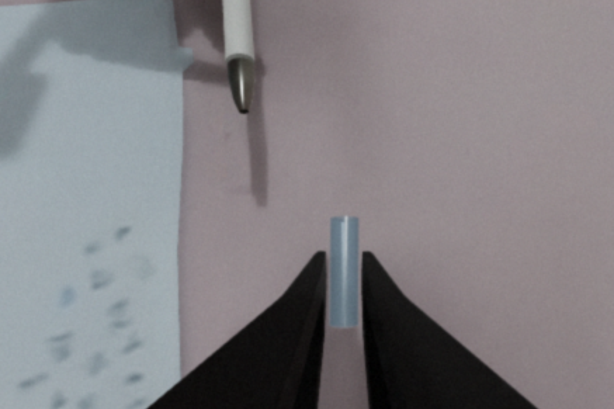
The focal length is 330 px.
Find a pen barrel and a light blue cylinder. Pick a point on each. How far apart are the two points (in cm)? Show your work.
Pen barrel: at (232, 4), depth ≈ 10.4 cm
Light blue cylinder: at (339, 238), depth ≈ 10.7 cm
Gap in the image plane ≈ 8.1 cm
Depth gap = 10.7 − 10.4 = 0.3 cm
Distance = √(gap in the image plane² + depth gap²) = √(8.1² + 0.3²) = 8.1 cm
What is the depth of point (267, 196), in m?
0.164
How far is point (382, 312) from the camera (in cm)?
6.9
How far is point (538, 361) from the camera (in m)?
0.149
